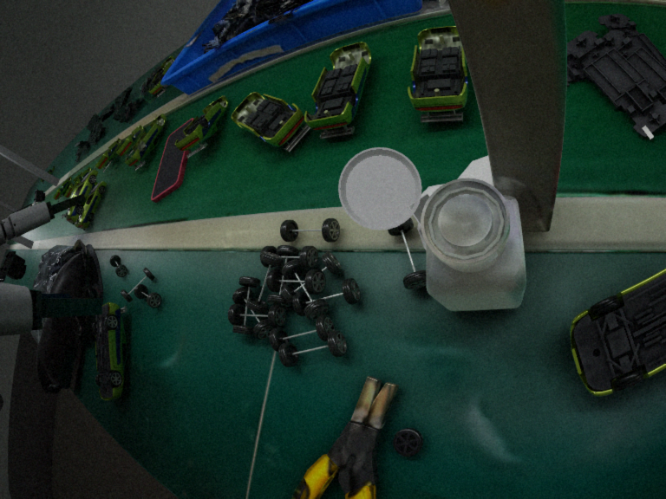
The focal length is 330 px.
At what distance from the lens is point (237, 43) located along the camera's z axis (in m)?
0.469

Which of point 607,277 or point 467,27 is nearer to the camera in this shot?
point 467,27

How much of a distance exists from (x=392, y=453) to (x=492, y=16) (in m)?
0.252

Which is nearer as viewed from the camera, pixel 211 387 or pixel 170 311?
pixel 211 387

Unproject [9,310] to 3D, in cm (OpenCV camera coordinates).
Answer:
(-28.1, 5.3, 19.0)

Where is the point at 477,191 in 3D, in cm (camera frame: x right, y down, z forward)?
(6.7, -2.7, 14.3)

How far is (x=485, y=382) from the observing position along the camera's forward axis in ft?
0.639

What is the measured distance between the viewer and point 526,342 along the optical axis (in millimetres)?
190

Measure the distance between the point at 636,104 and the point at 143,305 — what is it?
617mm

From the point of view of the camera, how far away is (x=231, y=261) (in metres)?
0.356

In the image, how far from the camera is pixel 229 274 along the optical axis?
1.148 feet

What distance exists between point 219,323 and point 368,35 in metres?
0.431

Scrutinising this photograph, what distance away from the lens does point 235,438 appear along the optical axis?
0.882ft

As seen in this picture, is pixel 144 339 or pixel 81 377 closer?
pixel 144 339

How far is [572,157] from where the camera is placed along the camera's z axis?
0.221m

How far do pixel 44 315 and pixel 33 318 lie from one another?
0.029 metres

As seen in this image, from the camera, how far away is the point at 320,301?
25.8cm
